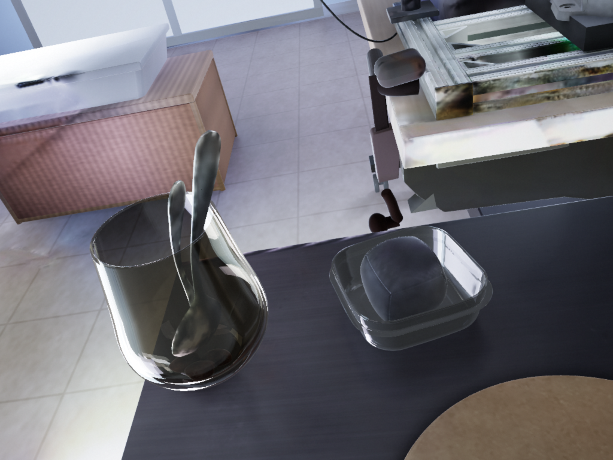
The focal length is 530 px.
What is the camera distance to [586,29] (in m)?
0.548

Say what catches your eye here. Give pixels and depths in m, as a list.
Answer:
- silver utensil [207, 175]: 0.250 m

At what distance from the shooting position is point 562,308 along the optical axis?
0.327 meters

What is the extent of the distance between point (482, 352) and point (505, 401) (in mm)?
43

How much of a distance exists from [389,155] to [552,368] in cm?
43.0

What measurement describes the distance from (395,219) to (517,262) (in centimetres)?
28.9

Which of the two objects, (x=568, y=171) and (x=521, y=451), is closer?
(x=521, y=451)

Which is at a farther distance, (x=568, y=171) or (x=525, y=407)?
(x=568, y=171)

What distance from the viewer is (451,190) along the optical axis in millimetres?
622

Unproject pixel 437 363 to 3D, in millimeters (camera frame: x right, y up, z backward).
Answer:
(77, -79, -311)

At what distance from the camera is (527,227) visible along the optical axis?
39.4 centimetres

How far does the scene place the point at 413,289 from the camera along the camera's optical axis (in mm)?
310

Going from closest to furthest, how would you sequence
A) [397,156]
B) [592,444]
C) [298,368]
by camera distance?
[592,444]
[298,368]
[397,156]

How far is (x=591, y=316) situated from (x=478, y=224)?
0.373ft

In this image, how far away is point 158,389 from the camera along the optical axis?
0.334 m

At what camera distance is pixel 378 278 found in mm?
318

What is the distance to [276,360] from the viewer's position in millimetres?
336

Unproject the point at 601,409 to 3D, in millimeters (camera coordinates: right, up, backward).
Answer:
(145, -88, -259)
